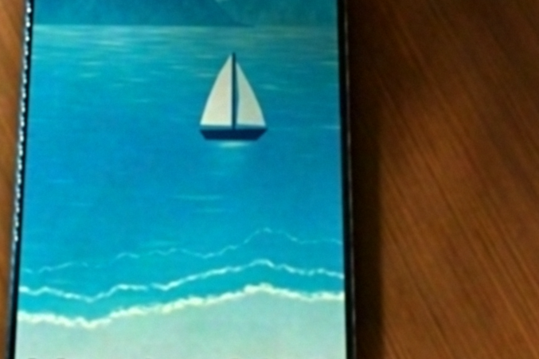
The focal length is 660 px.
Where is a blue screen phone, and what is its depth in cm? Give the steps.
Location: (111, 349)
Opposite edges: (16, 159), (350, 159)
Size in pixels = 350 - 16 = 334 px
True size ≈ 7.7 cm
Distance from the camera = focal length · true size / size in pixels = 660 · 7.7 / 334 = 15.2 cm
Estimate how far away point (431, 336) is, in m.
0.16
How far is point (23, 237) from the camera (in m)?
0.15
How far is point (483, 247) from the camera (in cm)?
16.2
